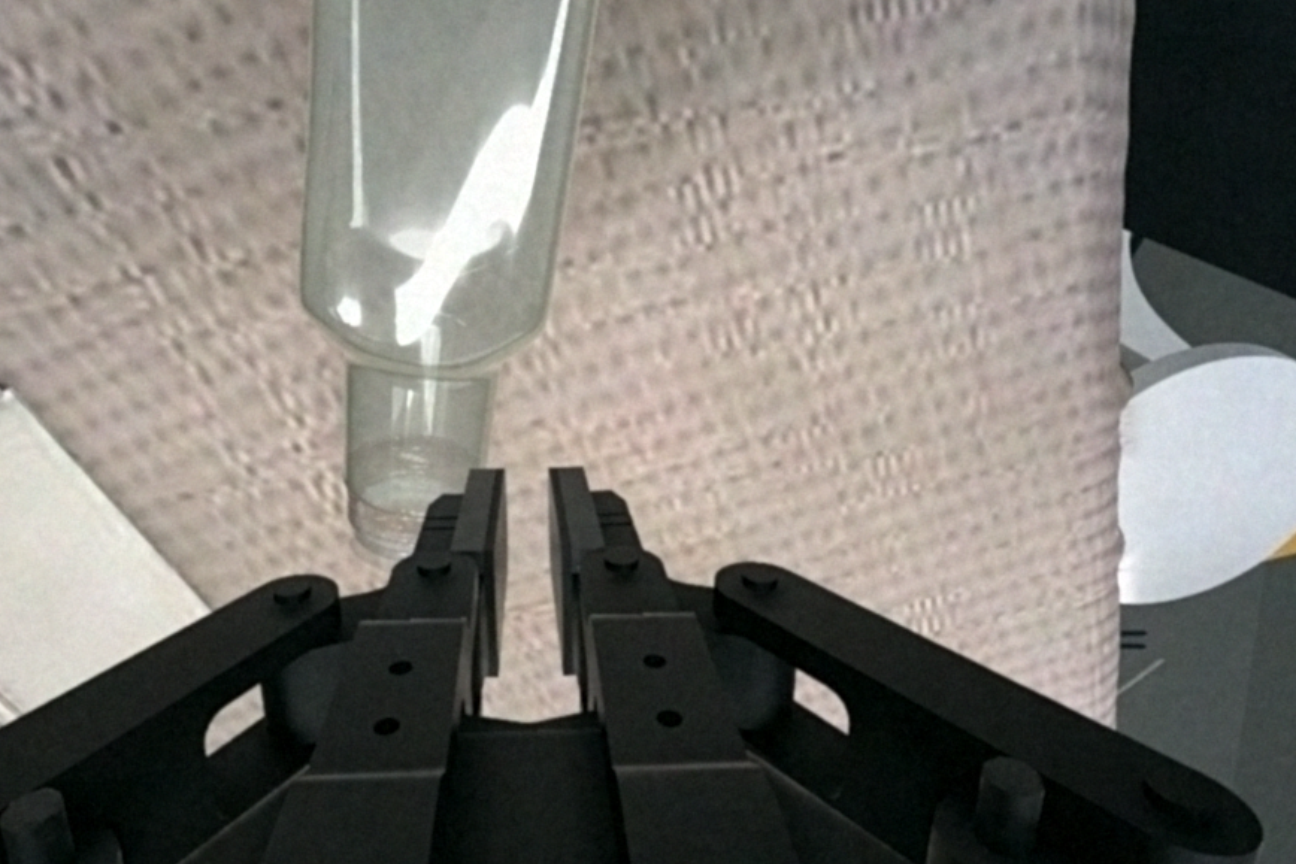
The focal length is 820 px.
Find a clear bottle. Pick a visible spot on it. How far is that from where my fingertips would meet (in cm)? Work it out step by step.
Where the fingertips would meet: pixel (527, 529), depth ≈ 15.4 cm
Clear bottle: pixel (426, 35), depth ≈ 15.0 cm
Ahead = object depth − fingertip depth = 15.0 − 15.4 = -0.4 cm
Right of the fingertips ≈ -1.9 cm
Down from the fingertips ≈ -9.1 cm
Distance = √(ahead² + right² + down²) = √((-0.4)² + (-1.9)² + (-9.1)²) = 9.3 cm
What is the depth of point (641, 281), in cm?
23.9
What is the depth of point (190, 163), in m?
0.216
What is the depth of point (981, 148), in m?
0.228
